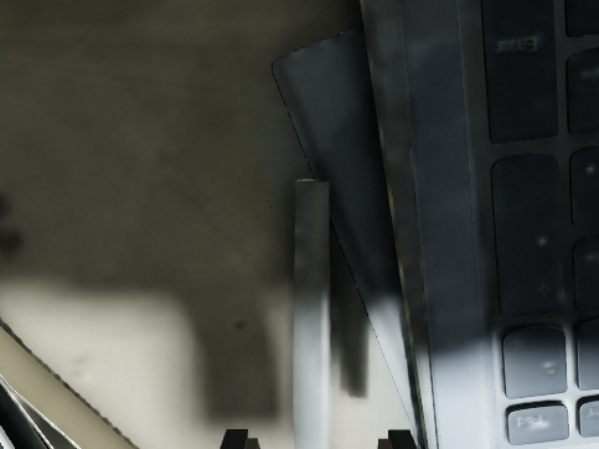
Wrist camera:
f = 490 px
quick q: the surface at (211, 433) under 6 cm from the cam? no
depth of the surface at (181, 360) around 12.9 cm
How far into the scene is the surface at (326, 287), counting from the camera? around 11.7 cm
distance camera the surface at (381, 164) around 11.3 cm
